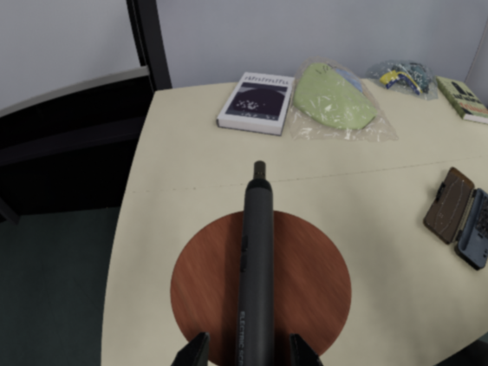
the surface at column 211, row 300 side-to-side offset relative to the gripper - left by 19mm
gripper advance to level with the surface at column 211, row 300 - 17mm
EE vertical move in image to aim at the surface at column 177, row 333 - down
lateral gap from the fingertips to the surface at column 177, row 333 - left by 118mm
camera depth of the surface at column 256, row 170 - 153mm
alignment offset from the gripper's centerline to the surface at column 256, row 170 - right by 1mm; up by 51mm
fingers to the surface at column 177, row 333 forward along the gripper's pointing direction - 138mm
